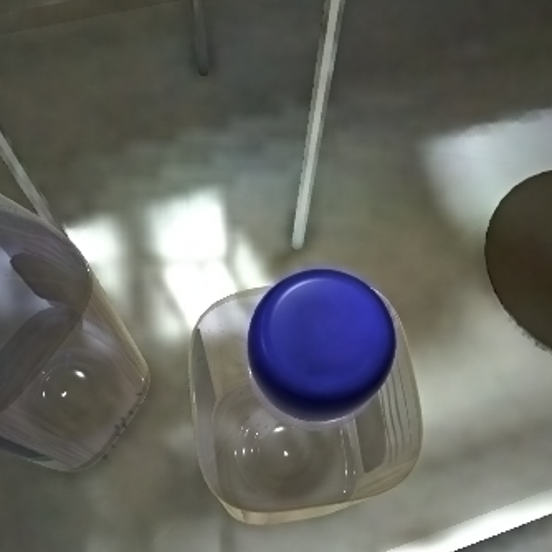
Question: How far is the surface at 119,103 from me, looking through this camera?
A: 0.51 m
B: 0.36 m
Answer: B

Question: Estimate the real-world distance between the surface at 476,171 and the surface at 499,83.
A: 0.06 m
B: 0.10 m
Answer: A

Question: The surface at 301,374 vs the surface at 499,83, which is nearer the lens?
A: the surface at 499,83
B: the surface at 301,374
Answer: B

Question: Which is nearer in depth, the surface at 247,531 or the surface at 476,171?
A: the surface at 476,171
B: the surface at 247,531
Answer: B

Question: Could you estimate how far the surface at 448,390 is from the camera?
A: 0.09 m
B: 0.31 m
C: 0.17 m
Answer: B

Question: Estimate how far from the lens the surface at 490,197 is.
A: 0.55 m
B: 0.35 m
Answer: B

